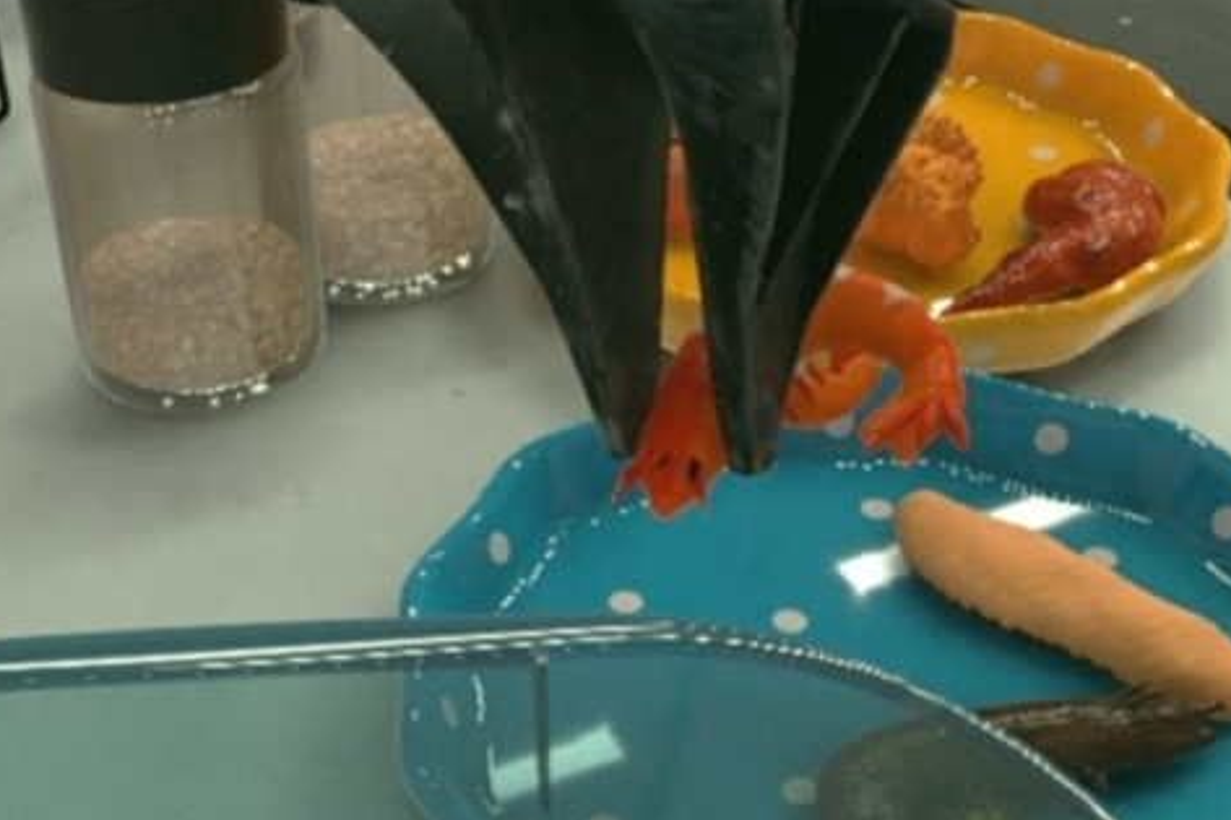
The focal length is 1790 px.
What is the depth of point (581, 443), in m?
0.393
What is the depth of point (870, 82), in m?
0.272
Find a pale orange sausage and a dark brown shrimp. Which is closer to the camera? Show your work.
Pale orange sausage: at (964, 563), depth: about 36.2 cm
Dark brown shrimp: at (1081, 743), depth: about 32.1 cm
Comparison: 32.1 < 36.2
Closer: dark brown shrimp
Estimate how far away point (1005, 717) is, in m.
0.324
